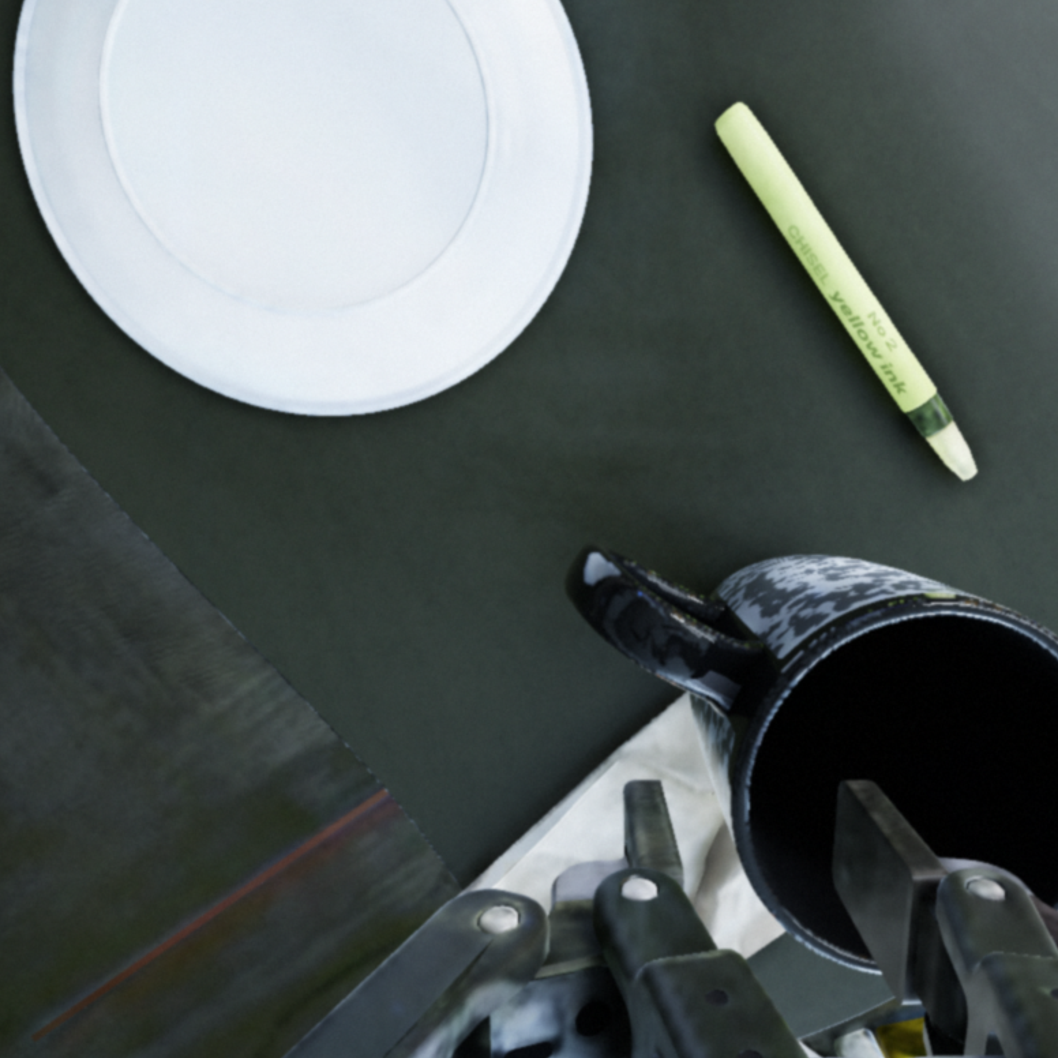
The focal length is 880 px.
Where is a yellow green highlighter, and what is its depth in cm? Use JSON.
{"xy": [791, 195], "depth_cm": 30.3}
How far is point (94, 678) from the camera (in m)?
1.01
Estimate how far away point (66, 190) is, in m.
0.29
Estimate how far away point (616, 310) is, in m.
0.32
